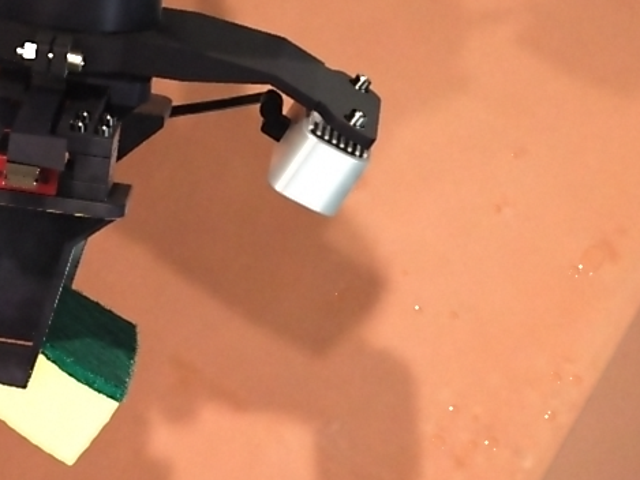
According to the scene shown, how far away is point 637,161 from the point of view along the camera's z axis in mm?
1567

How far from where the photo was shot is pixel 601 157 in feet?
5.129

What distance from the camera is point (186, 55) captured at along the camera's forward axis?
1.261 m

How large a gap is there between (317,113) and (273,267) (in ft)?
0.839

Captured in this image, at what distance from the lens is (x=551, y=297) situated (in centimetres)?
154.6

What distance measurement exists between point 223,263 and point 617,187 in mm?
155

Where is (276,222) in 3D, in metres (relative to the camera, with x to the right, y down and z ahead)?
(-0.016, -0.006, 1.522)

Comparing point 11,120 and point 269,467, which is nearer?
point 11,120

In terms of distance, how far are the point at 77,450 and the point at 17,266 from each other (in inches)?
2.41

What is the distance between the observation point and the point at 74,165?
1229 millimetres

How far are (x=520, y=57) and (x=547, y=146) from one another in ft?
0.113

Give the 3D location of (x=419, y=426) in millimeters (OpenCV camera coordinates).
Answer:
(36, 67, 1520)

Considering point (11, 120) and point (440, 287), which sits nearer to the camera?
point (11, 120)

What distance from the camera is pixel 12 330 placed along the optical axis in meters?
1.273

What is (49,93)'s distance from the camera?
4.115 feet

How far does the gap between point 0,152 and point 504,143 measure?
36.3cm

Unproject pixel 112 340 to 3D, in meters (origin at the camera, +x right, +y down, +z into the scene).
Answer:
(-0.064, 0.031, 1.315)

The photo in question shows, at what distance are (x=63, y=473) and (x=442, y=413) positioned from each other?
0.142 meters

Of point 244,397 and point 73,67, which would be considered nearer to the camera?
point 73,67

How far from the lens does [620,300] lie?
1.553 metres

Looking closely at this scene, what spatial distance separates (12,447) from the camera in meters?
1.476
